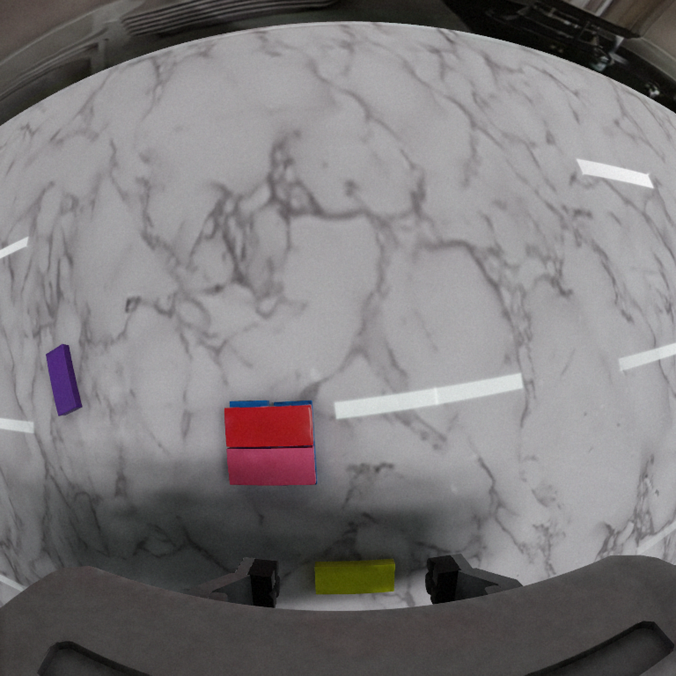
In the pointing direction, the distance still to close between the jaws and the red block seen at 292,430 is 25 millimeters.
Relative to where the gripper currently aims, point 338,467 lies 6 millimeters left and 41 millimeters up.
For the tool tip to get to the yellow block seen at 379,578, move it 16 millimeters right, 24 millimeters down and 32 millimeters forward.
I need to move sideways to line up with the red block seen at 292,430, and the move is 28 millimeters left.
The fingertips would draw even with the purple block seen at 68,401 after a forward move of 32 millimeters.
Relative to where the gripper currently aims, the purple block seen at 68,401 lies 176 millimeters left and 67 millimeters up.
